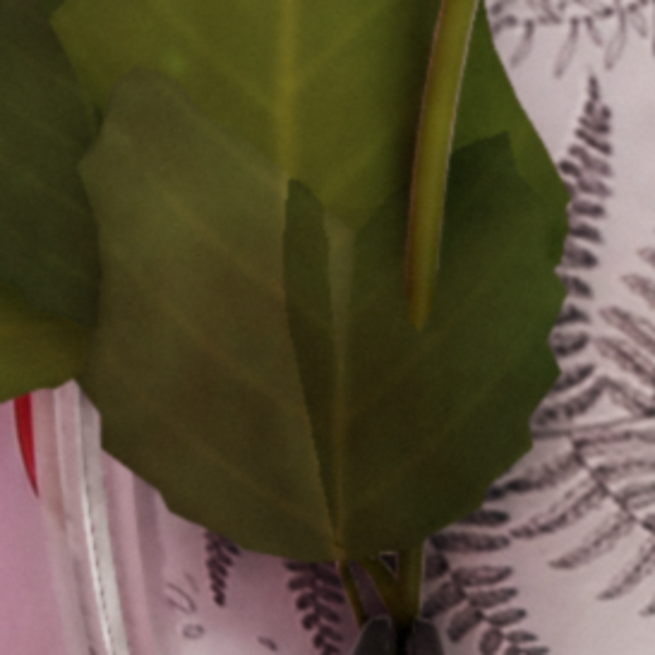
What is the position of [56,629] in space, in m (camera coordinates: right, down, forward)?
(-0.089, 0.096, 0.170)

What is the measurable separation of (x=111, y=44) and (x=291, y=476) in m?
0.071

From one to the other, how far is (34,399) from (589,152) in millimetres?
159

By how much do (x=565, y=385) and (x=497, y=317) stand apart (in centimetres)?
1.6

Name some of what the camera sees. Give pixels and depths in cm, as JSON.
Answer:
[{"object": "rose", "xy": [164, 212], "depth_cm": 8.6}]

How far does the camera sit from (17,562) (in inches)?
6.24

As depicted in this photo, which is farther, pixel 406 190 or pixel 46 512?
pixel 46 512

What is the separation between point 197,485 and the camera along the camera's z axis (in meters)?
0.084

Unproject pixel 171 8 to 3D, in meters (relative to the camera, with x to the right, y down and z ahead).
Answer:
(-0.027, -0.049, 0.088)

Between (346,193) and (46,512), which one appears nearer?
(346,193)

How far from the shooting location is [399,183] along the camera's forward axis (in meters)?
0.086

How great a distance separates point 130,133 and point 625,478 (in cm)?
9.0

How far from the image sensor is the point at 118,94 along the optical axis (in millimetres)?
87

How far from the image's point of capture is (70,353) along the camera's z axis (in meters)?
0.084

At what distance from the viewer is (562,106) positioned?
8.3 cm

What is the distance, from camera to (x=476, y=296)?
0.270 ft

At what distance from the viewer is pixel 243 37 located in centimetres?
8.8
